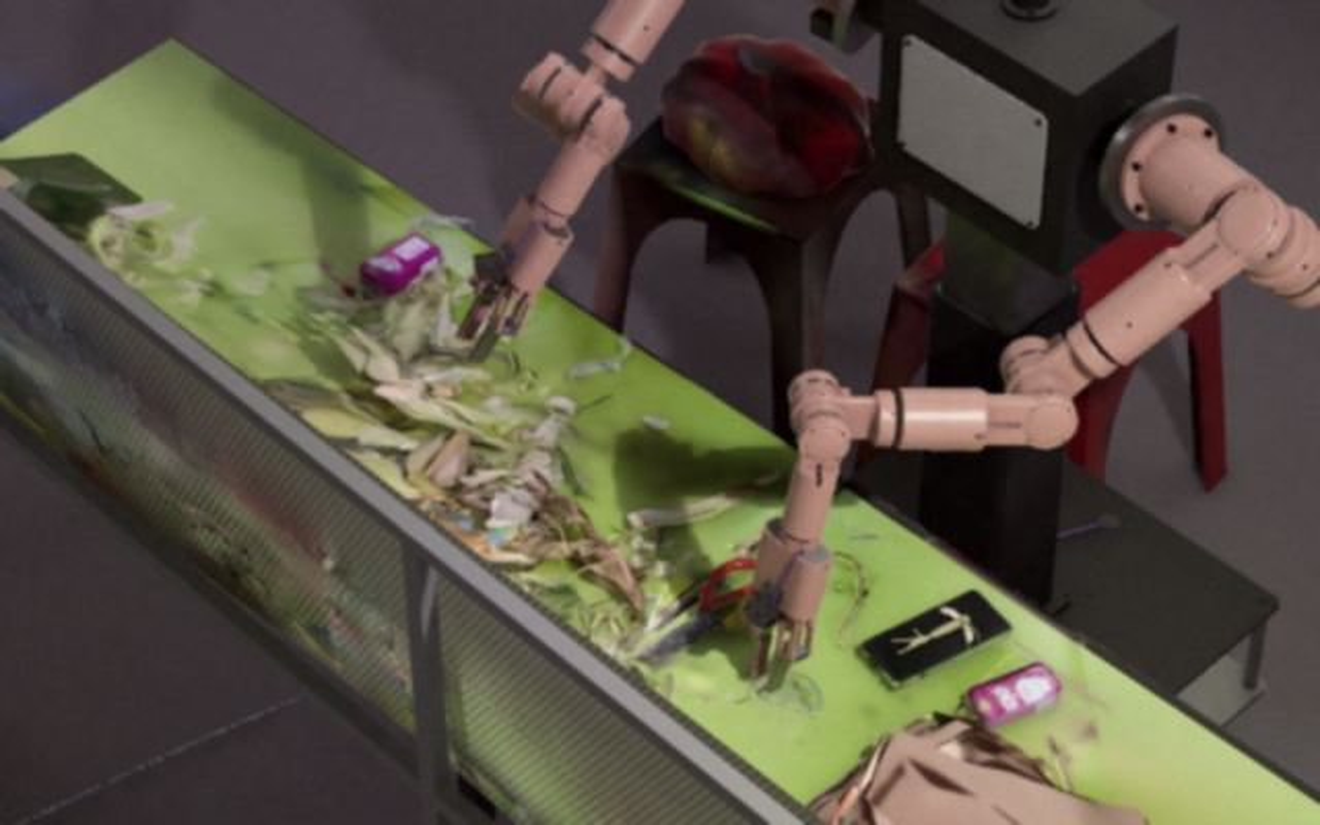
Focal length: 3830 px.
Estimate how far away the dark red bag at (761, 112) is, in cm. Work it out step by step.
Real size: about 28.2 cm
Edge pixels: (694, 53), (838, 181)
Size in pixels = sqrt((838 - 694)^2 + (181 - 53)^2) = 193 px
Depth = focal length * real size / size in pixels = 3830 * 28.2 / 193 = 559.6 cm
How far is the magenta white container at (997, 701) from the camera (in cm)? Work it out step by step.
Real size: about 11.8 cm
Edge pixels: (957, 717), (1055, 680)
Size in pixels = sqrt((1055 - 957)^2 + (717 - 680)^2) = 105 px
Depth = focal length * real size / size in pixels = 3830 * 11.8 / 105 = 430.4 cm
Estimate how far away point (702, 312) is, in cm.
597.5
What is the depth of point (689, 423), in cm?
462.8
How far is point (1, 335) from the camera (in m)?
4.576
